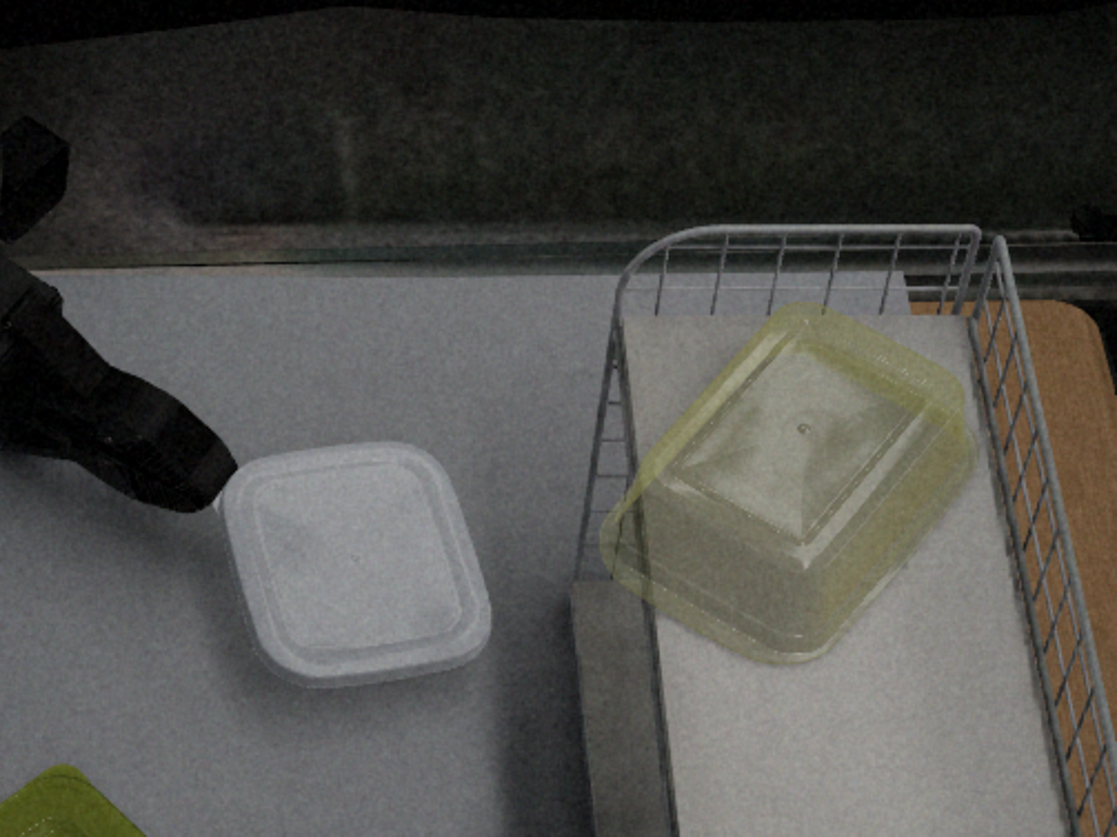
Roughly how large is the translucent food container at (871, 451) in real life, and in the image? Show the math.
Real span: about 14.9 cm
Opposite edges: (681, 623), (906, 348)
Span in pixels = sqrt((906 - 681)^2 + (623 - 348)^2) = 355 px
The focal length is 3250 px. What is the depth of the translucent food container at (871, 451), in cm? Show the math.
Depth = focal length * real span / span in pixels = 3250 * 14.9 / 355 = 136.4 cm
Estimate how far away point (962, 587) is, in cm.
130.1
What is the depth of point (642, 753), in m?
1.470
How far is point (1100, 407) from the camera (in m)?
1.656
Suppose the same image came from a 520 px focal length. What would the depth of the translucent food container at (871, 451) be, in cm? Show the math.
Depth = focal length * real span / span in pixels = 520 * 14.9 / 355 = 21.8 cm
